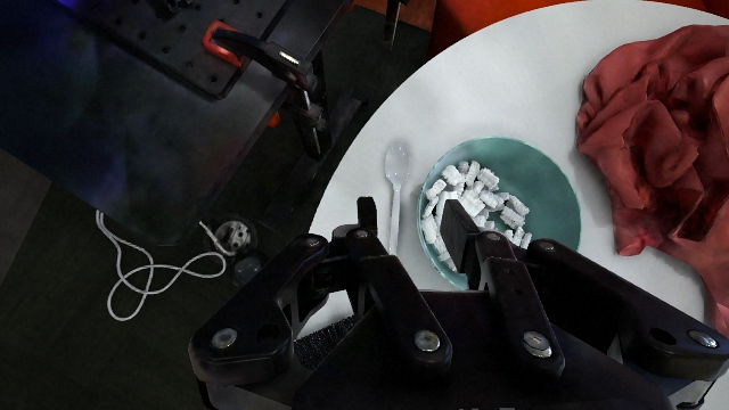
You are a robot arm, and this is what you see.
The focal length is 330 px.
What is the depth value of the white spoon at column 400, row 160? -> 39.5 cm
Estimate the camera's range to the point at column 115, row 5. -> 30.1 cm
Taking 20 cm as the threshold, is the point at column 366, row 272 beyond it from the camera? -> Nope
